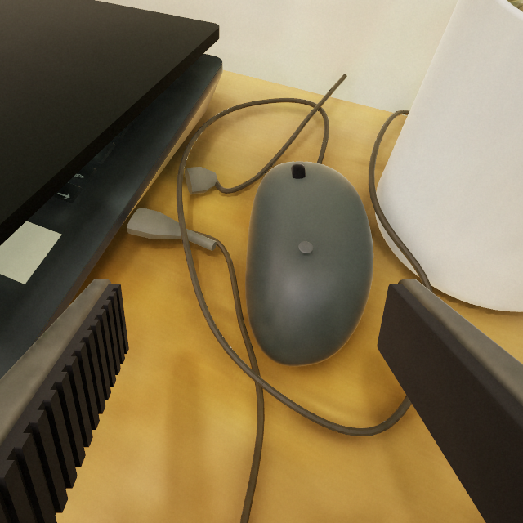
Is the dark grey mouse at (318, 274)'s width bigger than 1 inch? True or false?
true
